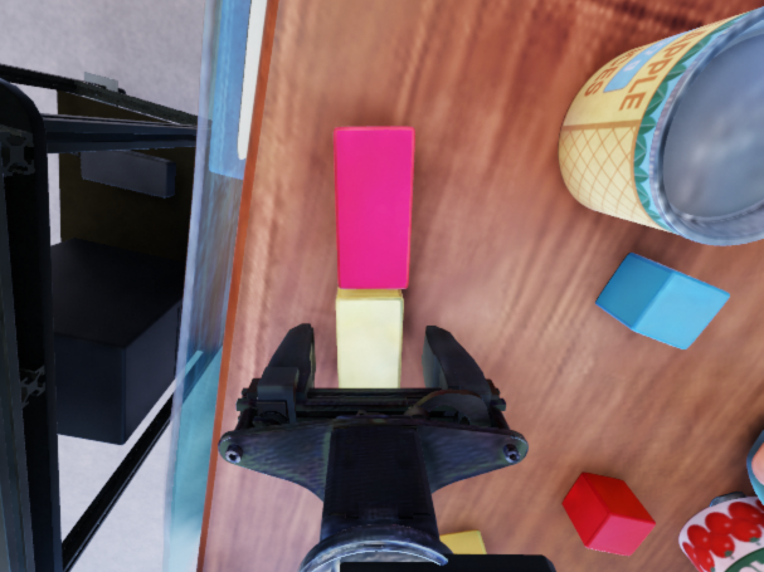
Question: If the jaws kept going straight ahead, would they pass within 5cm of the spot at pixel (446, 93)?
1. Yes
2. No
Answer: 2. No

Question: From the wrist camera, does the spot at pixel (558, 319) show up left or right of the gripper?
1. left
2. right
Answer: 2. right

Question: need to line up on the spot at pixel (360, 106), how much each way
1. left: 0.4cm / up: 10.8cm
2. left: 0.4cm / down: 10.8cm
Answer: 1. left: 0.4cm / up: 10.8cm

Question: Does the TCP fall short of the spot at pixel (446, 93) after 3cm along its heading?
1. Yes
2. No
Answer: 2. No

